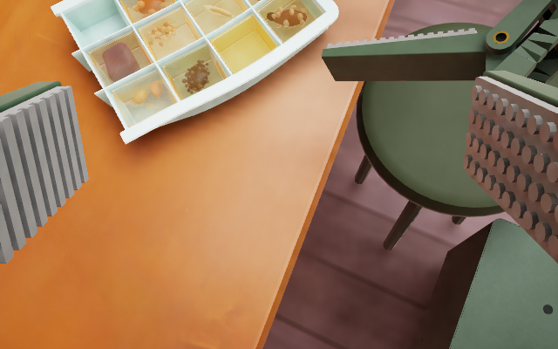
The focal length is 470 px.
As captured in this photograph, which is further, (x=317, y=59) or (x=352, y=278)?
(x=352, y=278)

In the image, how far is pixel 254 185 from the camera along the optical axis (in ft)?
0.904

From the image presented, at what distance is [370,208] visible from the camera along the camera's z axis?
39.85 inches

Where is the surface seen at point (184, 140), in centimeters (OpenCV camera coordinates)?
(-5.8, -2.1, 28.9)

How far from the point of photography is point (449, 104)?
603 millimetres

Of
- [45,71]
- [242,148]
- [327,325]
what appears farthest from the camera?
[327,325]

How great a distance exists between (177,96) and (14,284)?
142mm

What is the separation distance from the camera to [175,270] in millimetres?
264

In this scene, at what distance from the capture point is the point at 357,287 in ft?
3.160

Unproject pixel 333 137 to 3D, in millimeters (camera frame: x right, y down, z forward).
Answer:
(32, -22, 281)

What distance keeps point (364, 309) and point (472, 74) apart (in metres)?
0.806

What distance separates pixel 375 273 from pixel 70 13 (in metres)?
0.806

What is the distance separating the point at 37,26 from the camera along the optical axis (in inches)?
12.82

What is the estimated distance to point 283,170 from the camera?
27.7 cm

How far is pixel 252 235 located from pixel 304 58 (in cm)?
11.7

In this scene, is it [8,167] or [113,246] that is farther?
[113,246]

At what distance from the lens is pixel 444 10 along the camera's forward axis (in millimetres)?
1151

